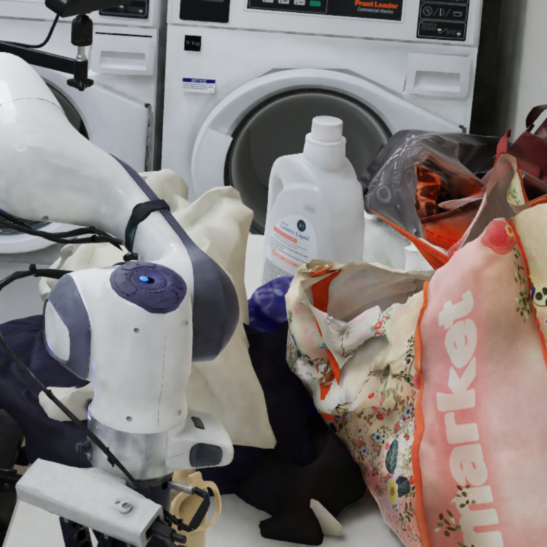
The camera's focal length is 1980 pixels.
From the spot at pixel (x=357, y=228) to the black cloth @ (x=306, y=449) it is 0.5m.
From the viewpoint of this photo, the black cloth @ (x=306, y=449) is 2.3m away.
Relative to the camera, the spot at pixel (x=174, y=459) sits at a depth of 1.8m.
The estimated depth of the spot at pixel (x=511, y=349) from the camera is 2.2m.
